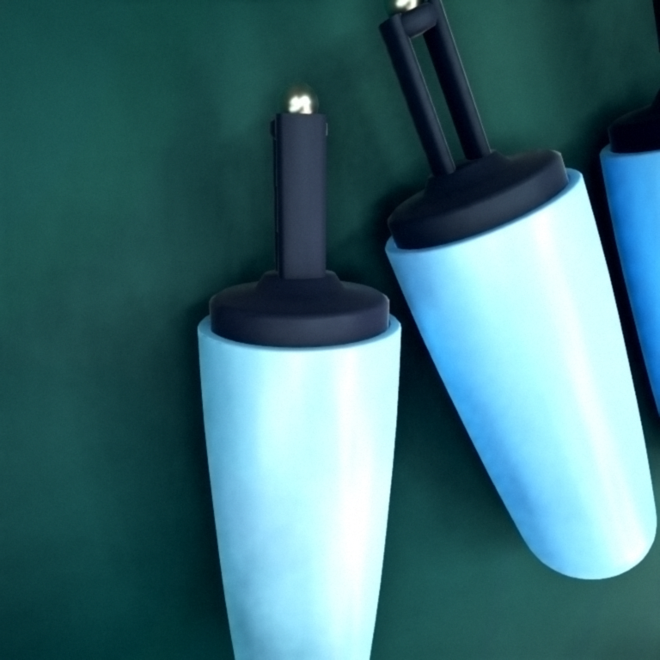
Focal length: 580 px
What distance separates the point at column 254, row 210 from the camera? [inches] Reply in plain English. Seen from the camera, the point at column 254, row 210 lies at a depth of 5.1 inches.
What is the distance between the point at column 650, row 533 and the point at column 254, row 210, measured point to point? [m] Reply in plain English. The point at column 650, row 533 and the point at column 254, row 210 sit about 0.114 meters from each other.
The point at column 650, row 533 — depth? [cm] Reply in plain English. In this image, the depth of the point at column 650, row 533 is roughly 13.1 centimeters.
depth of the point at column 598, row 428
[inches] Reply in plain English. In this image, the depth of the point at column 598, row 428 is roughly 4.5 inches.
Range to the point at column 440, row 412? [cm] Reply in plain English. The point at column 440, row 412 sits 14.9 centimeters from the camera.
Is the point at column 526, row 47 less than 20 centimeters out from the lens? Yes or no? yes
